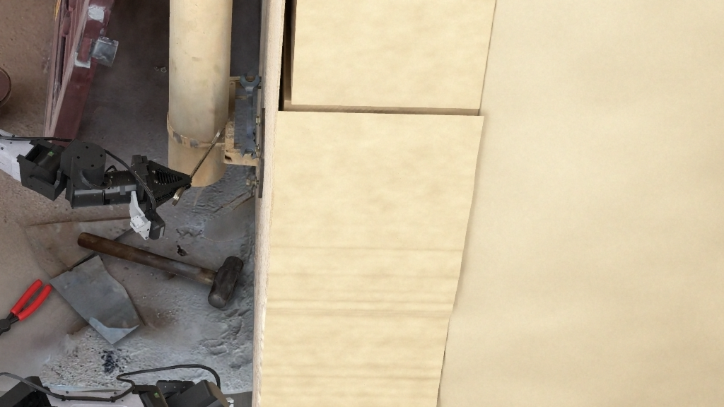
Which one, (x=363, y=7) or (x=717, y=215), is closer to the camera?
(x=363, y=7)

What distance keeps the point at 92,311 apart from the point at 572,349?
0.952 metres

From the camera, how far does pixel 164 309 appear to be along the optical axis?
4170 millimetres

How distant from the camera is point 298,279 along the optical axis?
3.528m

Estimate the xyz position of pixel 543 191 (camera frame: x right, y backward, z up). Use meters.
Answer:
(0.276, -3.399, 0.018)

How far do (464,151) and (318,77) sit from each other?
0.263 meters

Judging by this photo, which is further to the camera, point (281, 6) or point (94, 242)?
point (94, 242)

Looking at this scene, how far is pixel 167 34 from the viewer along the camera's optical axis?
4.625 metres

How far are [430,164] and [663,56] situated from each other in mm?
390

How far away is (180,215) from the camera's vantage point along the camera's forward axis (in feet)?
14.174

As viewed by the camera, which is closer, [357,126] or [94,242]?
[357,126]

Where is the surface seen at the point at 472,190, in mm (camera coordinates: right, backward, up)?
(167, -3373, 20)

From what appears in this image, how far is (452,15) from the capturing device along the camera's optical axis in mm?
3103

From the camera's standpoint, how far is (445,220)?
134.93 inches

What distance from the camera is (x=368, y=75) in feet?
10.470

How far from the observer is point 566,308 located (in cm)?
362.6

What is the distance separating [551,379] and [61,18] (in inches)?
54.24
